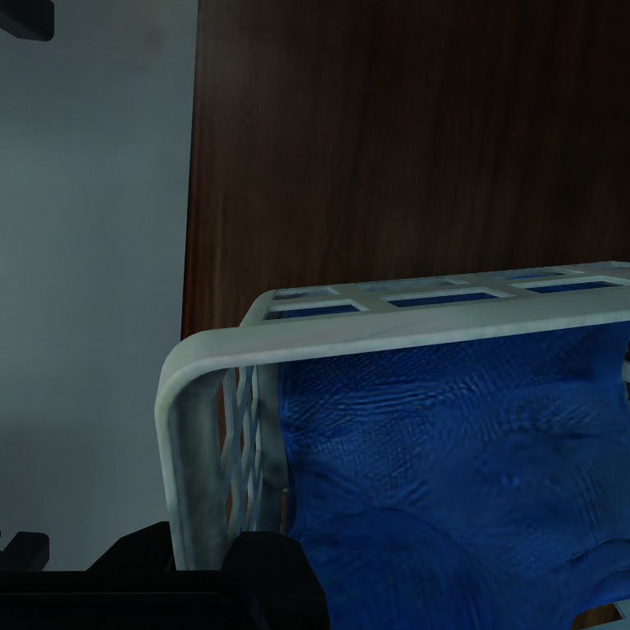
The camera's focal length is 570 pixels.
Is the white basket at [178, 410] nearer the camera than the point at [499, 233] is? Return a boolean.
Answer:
true
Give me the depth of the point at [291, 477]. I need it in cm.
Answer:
15.2cm
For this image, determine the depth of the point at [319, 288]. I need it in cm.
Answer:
13.8cm
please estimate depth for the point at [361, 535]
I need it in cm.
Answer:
13.7cm
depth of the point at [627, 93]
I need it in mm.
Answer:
176mm
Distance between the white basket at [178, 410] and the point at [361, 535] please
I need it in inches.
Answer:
3.0in
